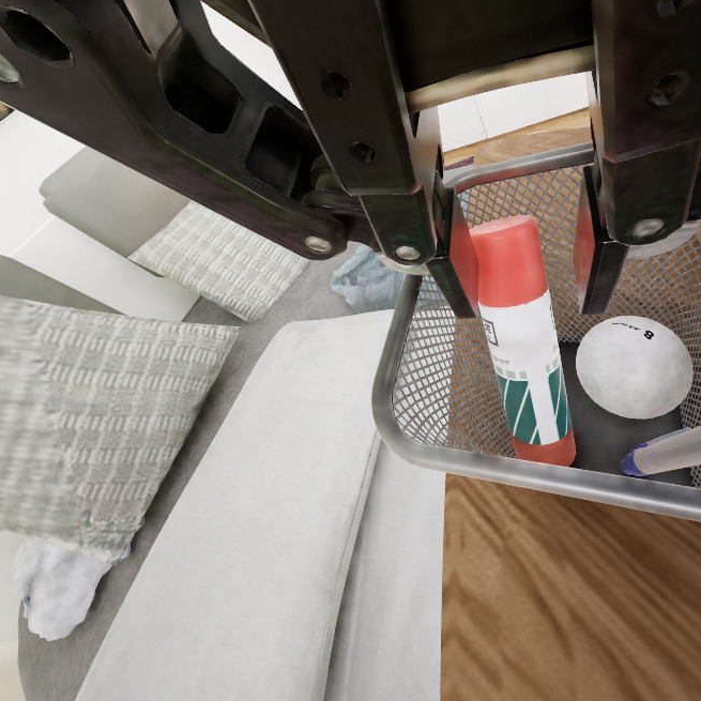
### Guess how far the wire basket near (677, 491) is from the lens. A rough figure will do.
Approximately 5 centimeters.

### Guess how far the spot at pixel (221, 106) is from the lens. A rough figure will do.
Approximately 7 centimeters.

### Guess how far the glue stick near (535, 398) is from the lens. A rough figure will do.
Approximately 12 centimeters.

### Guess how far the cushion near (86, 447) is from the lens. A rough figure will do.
Approximately 91 centimeters.

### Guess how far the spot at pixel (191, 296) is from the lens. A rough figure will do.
Approximately 158 centimeters.

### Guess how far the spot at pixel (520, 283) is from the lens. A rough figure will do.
Approximately 10 centimeters.

